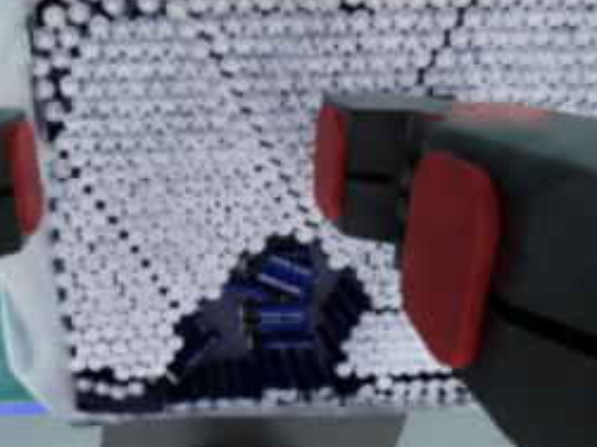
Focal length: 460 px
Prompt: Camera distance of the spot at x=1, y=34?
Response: 17.6 cm

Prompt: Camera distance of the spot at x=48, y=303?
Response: 22.5 cm

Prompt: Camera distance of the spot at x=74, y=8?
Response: 18.6 cm

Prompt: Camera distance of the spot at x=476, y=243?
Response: 7.5 cm

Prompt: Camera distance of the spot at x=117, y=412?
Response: 27.0 cm

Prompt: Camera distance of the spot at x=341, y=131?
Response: 13.9 cm

